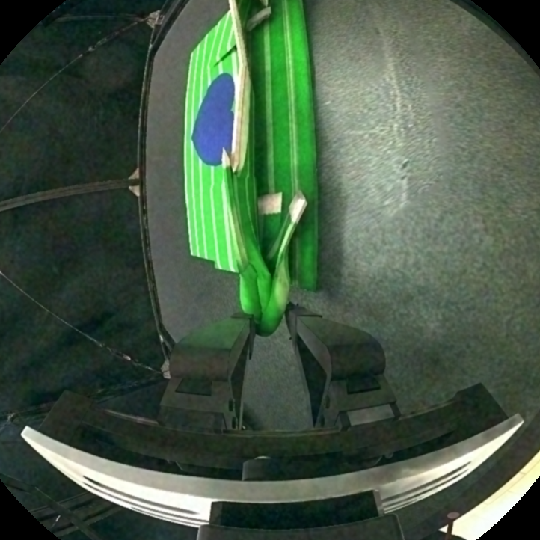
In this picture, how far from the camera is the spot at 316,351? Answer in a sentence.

The spot at 316,351 sits 8.2 centimeters from the camera.

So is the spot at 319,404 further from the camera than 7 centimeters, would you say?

yes

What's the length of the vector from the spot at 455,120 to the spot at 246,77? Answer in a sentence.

The distance of the spot at 455,120 from the spot at 246,77 is about 12.9 centimeters.

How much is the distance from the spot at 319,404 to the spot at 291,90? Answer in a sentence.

The Euclidean distance from the spot at 319,404 to the spot at 291,90 measures 19.6 centimeters.

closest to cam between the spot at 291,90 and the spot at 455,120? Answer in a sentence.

Between the spot at 455,120 and the spot at 291,90, the nearer to the camera turns out to be the spot at 455,120.

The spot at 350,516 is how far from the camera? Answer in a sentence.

The camera depth at the spot at 350,516 is 1.9 centimeters.

